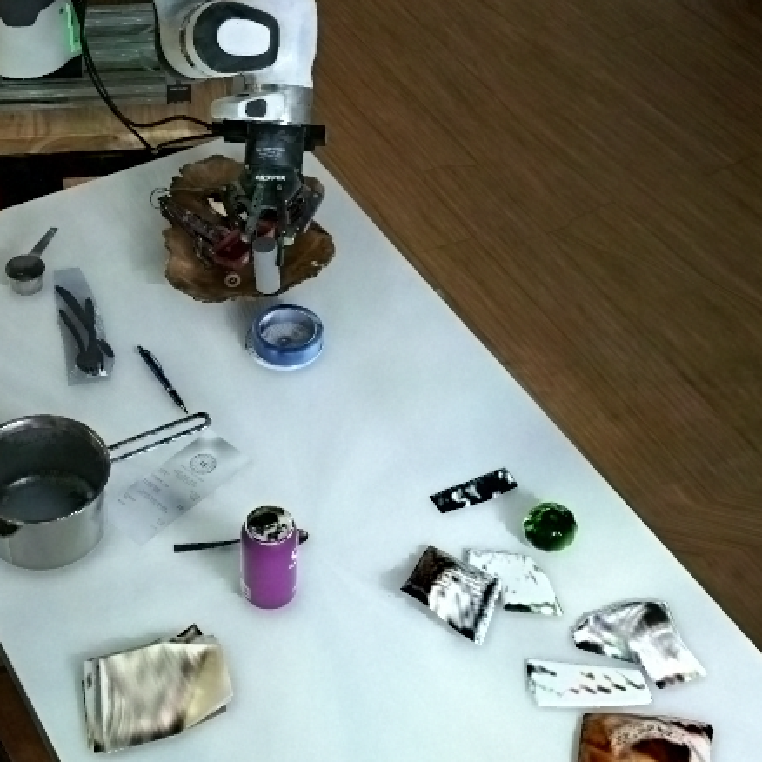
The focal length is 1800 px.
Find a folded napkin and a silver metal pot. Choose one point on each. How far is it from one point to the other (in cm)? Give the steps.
Folded napkin: pixel (134, 701), depth ≈ 200.1 cm
Silver metal pot: pixel (23, 503), depth ≈ 222.4 cm
Difference across the image ≈ 25.5 cm
Depth difference = 222.4 - 200.1 = 22.3 cm
Distance = √(difference across the image² + depth difference²) = √(25.5² + 22.3²) = 33.9 cm
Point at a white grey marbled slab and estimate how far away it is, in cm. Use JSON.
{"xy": [651, 621], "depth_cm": 207.0}
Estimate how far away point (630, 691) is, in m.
2.01
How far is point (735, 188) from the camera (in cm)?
378.4
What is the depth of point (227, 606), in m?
2.11
